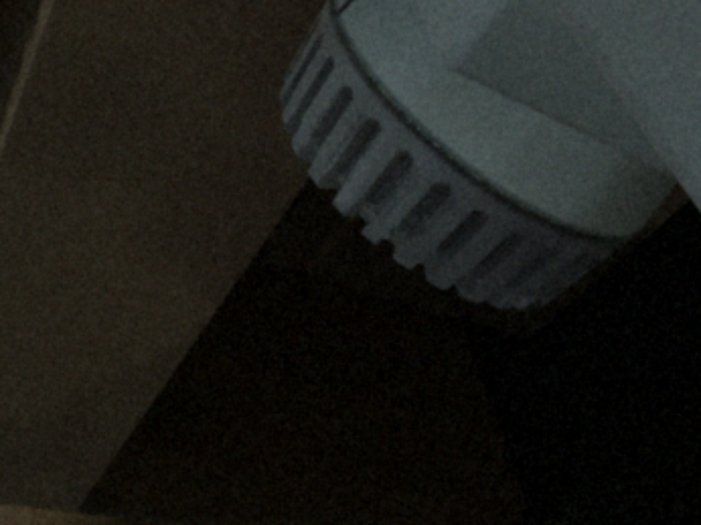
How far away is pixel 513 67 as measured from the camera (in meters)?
0.075

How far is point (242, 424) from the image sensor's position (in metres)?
0.605

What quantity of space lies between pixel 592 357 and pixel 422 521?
0.255 metres

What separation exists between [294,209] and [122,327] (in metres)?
0.319

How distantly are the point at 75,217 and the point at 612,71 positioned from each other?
0.225 metres

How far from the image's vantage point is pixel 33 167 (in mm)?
229

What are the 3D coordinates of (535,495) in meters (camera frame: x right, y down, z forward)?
(0.184, 0.235, 0.787)

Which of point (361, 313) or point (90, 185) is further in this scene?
point (361, 313)

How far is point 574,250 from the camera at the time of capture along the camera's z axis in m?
0.109

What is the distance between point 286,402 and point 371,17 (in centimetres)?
56.9

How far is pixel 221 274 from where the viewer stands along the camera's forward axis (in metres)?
0.280

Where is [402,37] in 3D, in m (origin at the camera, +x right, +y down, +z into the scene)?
(0.006, -0.029, 0.100)

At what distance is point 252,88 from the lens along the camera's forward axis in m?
0.225

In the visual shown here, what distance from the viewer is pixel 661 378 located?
73.1 cm

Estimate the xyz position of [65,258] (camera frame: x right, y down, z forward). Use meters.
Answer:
(-0.099, -0.002, 0.258)

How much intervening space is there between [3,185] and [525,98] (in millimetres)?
198

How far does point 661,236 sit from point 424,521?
0.356 m

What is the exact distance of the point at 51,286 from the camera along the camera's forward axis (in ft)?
0.875

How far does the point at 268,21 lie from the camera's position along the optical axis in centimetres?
21.1
